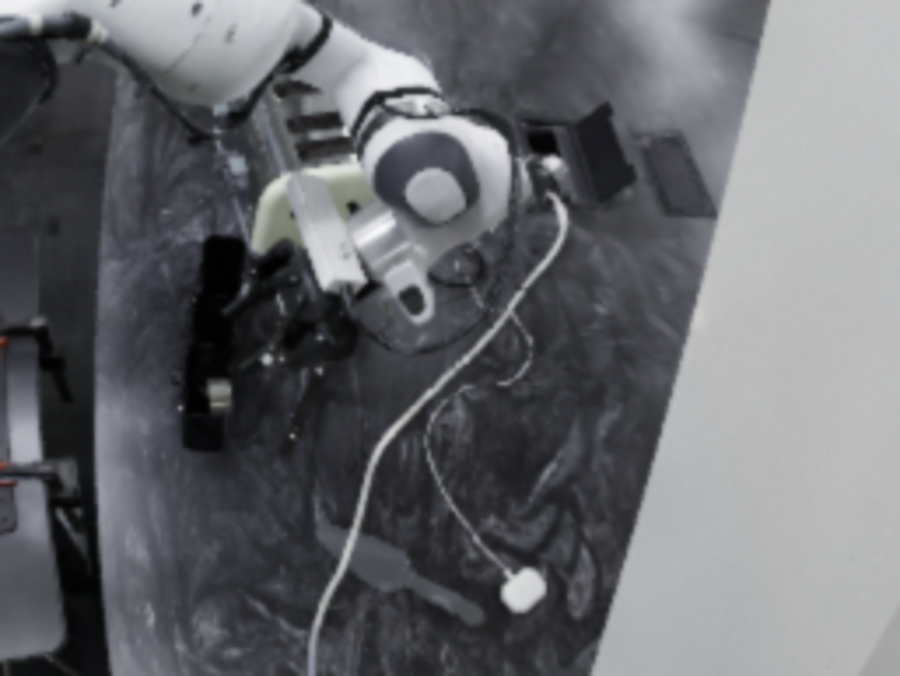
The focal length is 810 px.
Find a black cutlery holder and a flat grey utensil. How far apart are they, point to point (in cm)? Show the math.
Black cutlery holder: pixel (215, 271), depth ~ 103.4 cm
Flat grey utensil: pixel (365, 562), depth ~ 98.4 cm
Gap across the image ~ 44.6 cm
Depth gap = 103.4 - 98.4 = 5.0 cm
Straight-line distance = sqrt(gap across the image**2 + depth gap**2) = sqrt(44.6**2 + 5.0**2) = 44.9 cm
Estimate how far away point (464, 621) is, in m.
1.002
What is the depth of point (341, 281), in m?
0.675
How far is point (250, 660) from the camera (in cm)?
88.3
